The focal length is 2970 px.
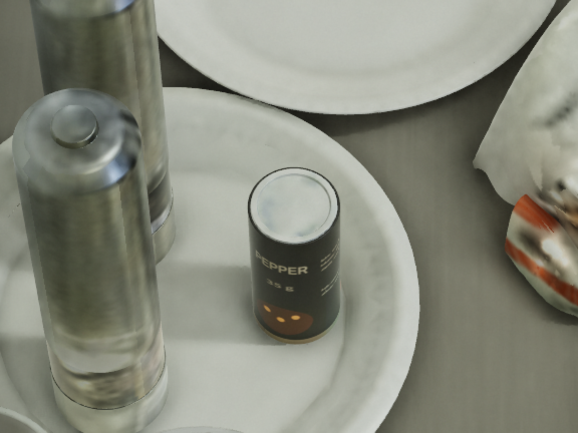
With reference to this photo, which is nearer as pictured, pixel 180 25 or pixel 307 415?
pixel 307 415

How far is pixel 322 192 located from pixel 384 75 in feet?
0.483

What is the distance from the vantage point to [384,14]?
1445mm

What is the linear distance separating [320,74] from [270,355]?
153 mm

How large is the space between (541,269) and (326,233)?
126 millimetres

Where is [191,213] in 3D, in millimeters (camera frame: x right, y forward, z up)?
(-46, 1389, 1)

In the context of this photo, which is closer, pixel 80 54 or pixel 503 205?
pixel 80 54

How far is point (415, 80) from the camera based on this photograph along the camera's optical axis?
141.0 centimetres

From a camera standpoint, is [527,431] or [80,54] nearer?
[80,54]

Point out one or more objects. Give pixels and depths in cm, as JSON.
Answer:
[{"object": "black pepper shaker", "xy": [286, 277], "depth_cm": 129.9}, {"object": "clear cylindrical shaker", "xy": [137, 397], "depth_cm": 130.5}]

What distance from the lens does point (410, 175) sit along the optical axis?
1.402 m

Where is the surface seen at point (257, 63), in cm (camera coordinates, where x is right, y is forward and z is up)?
(-1.5, 142.3, 7.3)

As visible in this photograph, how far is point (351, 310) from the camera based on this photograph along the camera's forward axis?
4.451 ft

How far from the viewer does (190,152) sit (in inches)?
55.14

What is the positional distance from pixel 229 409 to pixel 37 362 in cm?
9.1

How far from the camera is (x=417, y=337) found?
1.356 m

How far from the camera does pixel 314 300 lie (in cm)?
132.0

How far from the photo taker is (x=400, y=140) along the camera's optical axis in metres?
1.412
